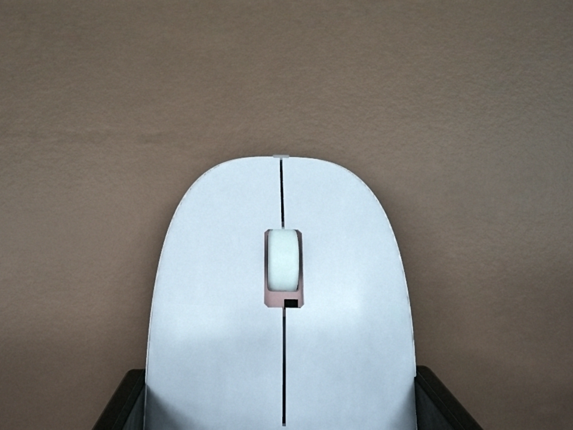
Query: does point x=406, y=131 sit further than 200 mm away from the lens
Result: no
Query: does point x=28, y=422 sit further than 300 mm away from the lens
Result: no
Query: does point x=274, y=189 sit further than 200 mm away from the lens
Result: no
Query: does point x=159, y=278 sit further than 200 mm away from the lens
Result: no
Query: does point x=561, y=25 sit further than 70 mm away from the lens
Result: yes
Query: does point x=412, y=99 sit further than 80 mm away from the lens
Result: yes
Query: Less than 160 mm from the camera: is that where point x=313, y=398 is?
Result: yes
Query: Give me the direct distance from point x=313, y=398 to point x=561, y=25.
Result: approximately 151 mm
